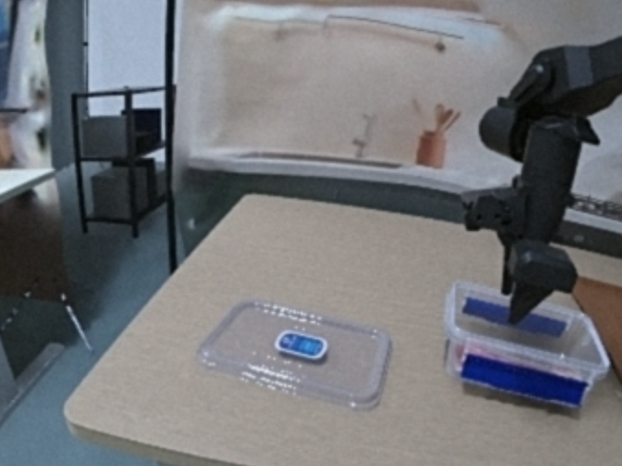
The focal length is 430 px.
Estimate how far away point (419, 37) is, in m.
0.815
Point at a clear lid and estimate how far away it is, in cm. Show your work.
Position in the image: (248, 329)
Endpoints: (214, 326), (386, 375)
Size in pixels = √((386 − 214)² + (375 − 326)²) = 179 px
True size ≈ 20.5 cm
Distance from the camera = focal length × true size ÷ size in pixels = 430 × 20.5 ÷ 179 = 49.2 cm
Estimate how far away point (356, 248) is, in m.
0.784
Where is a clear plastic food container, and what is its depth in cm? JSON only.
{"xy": [562, 349], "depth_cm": 50.1}
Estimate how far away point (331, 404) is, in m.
0.424
